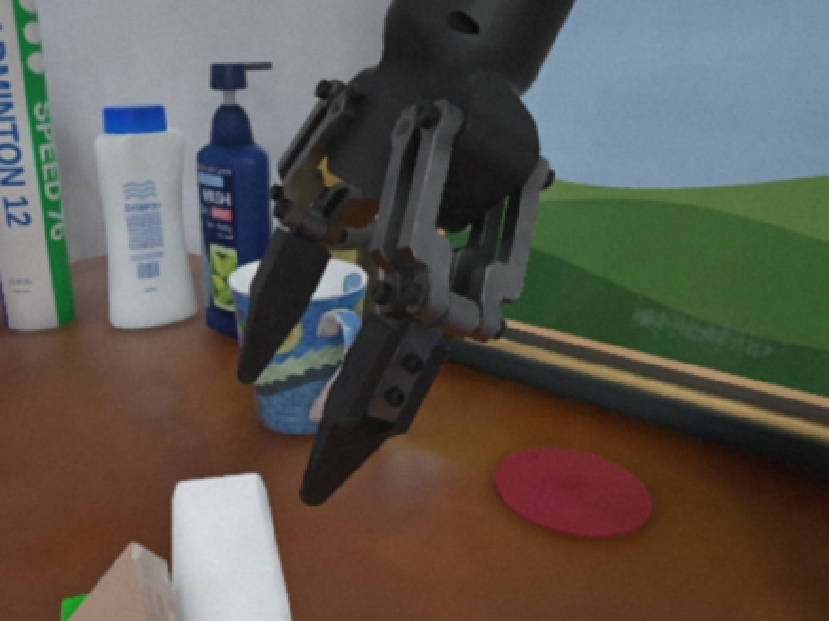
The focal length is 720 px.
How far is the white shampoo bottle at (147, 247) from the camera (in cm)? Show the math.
Physical span: about 20.1 cm
Opposite edges: (136, 104), (154, 325)
Span in the image = sqrt((154 - 136)^2 + (325 - 104)^2) = 222 px
Distance = focal length * physical span / span in the image = 720 * 20.1 / 222 = 65.2 cm
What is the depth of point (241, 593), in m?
0.265
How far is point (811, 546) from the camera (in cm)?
38.4
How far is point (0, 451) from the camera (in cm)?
48.3
